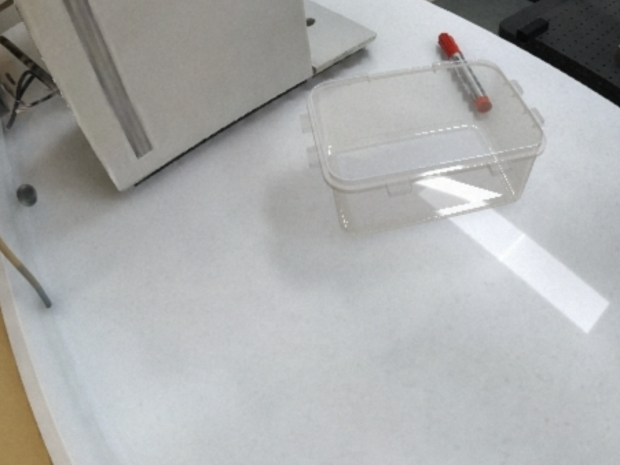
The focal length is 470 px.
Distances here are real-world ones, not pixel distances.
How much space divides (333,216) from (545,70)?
12.70 inches

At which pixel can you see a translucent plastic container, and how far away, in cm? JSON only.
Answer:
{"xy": [451, 134], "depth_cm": 43.1}

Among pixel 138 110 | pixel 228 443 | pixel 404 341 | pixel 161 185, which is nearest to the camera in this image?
pixel 228 443

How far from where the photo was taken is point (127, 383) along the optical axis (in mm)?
332

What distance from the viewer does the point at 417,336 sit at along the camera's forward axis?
32.8cm

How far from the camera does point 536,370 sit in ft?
0.978

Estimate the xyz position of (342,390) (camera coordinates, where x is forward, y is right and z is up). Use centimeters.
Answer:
(31.3, 2.2, -11.0)

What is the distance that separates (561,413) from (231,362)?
0.791 feet

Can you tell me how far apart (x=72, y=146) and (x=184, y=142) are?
0.175 meters

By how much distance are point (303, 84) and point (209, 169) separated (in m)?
0.151

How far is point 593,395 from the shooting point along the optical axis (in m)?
0.279

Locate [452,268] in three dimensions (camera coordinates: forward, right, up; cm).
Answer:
(35.5, 11.2, -3.0)

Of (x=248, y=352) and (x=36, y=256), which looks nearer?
(x=248, y=352)

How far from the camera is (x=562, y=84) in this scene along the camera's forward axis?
463mm

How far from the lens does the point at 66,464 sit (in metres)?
0.250

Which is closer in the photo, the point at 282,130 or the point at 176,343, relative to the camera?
the point at 176,343

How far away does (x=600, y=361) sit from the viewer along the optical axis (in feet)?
0.957

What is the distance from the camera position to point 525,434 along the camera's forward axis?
10.80 inches
